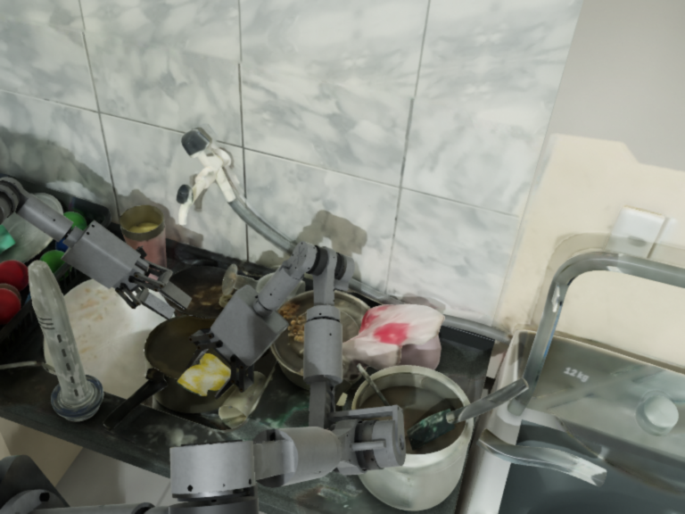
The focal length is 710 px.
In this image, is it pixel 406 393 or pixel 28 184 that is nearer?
pixel 406 393

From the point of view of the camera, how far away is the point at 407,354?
4.549 ft

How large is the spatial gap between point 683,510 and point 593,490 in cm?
15.8

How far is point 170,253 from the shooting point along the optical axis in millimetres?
1621

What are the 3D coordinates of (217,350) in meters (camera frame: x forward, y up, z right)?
(1.207, -0.158, -0.213)

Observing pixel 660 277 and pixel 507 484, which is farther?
pixel 507 484

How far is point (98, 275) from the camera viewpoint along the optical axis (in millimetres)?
1190

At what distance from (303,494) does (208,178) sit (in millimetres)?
604

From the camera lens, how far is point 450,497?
1235 mm

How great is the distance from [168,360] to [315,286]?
0.452 meters

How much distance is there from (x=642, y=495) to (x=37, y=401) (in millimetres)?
1134

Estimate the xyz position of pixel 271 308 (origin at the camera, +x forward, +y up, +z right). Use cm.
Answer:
(112.7, -8.1, -11.3)

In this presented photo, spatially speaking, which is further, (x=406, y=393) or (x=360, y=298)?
(x=360, y=298)

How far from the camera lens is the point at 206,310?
149.2cm

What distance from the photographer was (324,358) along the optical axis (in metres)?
1.009

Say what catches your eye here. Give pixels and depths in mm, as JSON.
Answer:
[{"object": "white wall tap", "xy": [203, 180], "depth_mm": 1353}, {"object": "translucent plastic tube", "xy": [77, 394], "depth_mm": 1276}, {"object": "grey hose", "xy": [275, 242], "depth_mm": 1468}]

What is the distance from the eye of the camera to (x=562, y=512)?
1.353 m

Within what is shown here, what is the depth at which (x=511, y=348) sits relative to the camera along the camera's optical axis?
4.506ft
